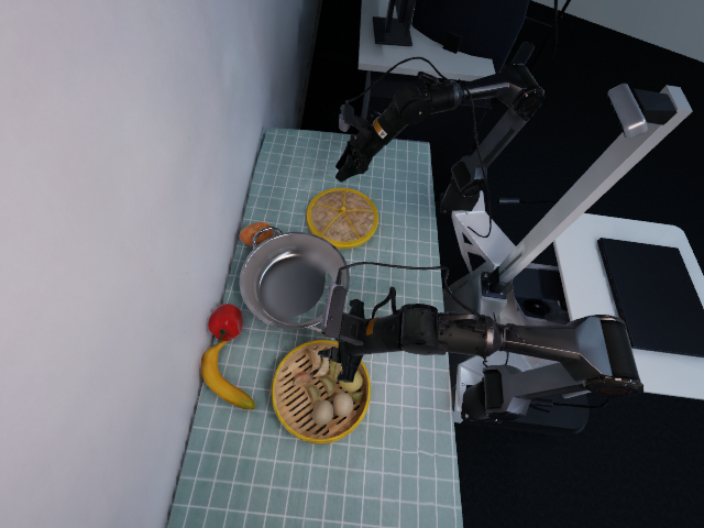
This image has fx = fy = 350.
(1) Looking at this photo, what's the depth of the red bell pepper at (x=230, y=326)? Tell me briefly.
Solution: Approximately 0.821 m.
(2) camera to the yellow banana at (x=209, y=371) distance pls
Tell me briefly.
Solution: The camera is 0.796 m from the yellow banana at (x=209, y=371).
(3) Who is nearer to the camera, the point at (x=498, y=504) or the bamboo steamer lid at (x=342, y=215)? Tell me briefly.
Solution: The bamboo steamer lid at (x=342, y=215) is closer.
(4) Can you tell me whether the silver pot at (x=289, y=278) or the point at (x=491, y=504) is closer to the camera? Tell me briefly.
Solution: It looks like the silver pot at (x=289, y=278) is nearer.
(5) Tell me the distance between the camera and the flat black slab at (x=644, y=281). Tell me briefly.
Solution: 0.958 m or so.
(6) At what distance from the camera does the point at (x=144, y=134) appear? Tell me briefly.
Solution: It's 0.509 m away.
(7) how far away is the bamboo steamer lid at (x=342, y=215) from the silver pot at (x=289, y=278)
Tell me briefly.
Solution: Roughly 0.250 m in a straight line.
